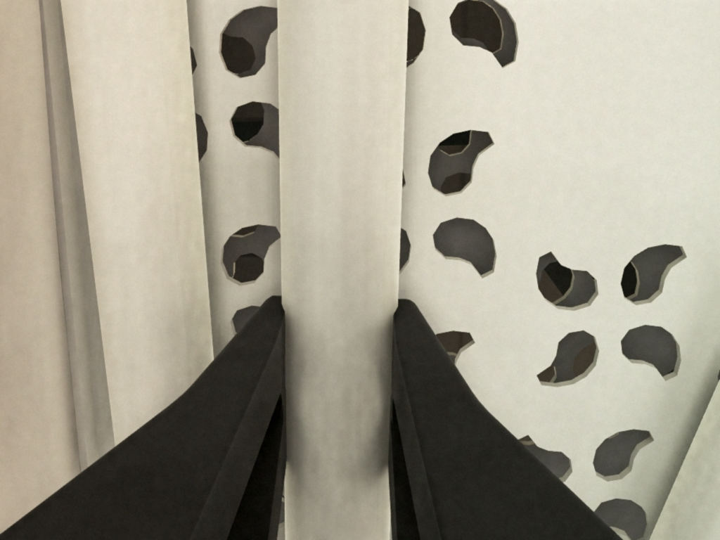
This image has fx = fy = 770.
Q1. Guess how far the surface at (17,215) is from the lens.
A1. 10.7 cm

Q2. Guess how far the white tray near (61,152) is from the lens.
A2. 11.7 cm

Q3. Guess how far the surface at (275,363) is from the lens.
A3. 9.7 cm

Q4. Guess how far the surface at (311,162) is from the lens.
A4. 9.6 cm

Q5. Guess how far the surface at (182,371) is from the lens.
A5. 11.5 cm

